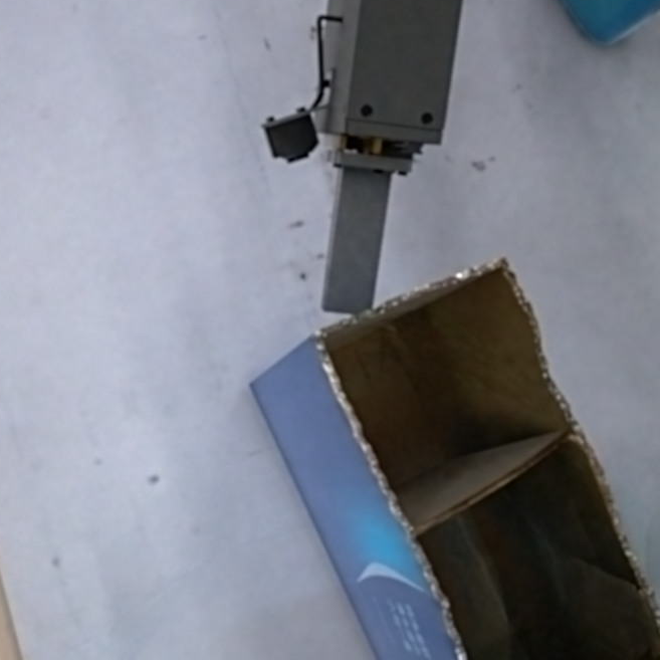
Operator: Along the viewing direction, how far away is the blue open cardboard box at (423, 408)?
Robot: ~26.1 in.
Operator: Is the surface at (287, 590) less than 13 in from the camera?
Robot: No.
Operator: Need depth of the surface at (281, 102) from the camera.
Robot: ~26.9 in.
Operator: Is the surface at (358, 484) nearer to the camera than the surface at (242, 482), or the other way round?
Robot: The surface at (358, 484).
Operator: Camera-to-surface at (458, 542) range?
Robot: ~25.8 in.
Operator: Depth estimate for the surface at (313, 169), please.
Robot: ~26.8 in.
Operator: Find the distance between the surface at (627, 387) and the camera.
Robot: ~27.9 in.
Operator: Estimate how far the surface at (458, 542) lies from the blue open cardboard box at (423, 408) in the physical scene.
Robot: ~3.2 in.
